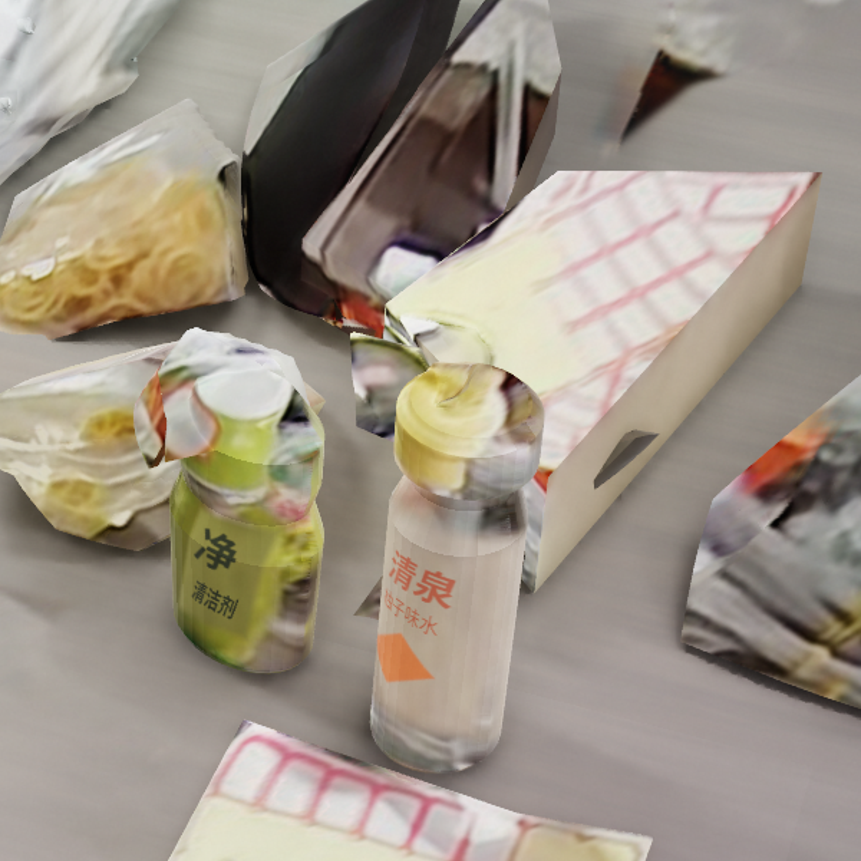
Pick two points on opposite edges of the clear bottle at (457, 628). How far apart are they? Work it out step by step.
True size ≈ 6.2 cm
Edge pixels: (379, 620), (513, 635)
Apparent size = √((513 - 379)² + (635 - 620)²) = 135 px
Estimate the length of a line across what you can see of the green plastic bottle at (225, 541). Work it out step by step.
True size ≈ 7.6 cm
Edge pixels: (171, 541), (323, 541)
Apparent size = 323 - 171 = 152 px
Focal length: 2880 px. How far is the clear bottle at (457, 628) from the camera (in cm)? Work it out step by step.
Distance from the camera = focal length · true size / apparent size = 2880 · 6.2 / 135 = 132.3 cm
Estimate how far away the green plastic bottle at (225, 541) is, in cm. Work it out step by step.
Distance from the camera = focal length · true size / apparent size = 2880 · 7.6 / 152 = 144.0 cm
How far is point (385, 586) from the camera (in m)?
1.306
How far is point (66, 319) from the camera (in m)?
1.604
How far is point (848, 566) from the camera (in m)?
1.423
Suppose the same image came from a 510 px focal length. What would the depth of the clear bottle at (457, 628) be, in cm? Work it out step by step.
Distance from the camera = focal length · true size / apparent size = 510 · 6.2 / 135 = 23.4 cm
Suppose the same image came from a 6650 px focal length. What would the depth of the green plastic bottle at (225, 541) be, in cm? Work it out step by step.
Distance from the camera = focal length · true size / apparent size = 6650 · 7.6 / 152 = 332.5 cm
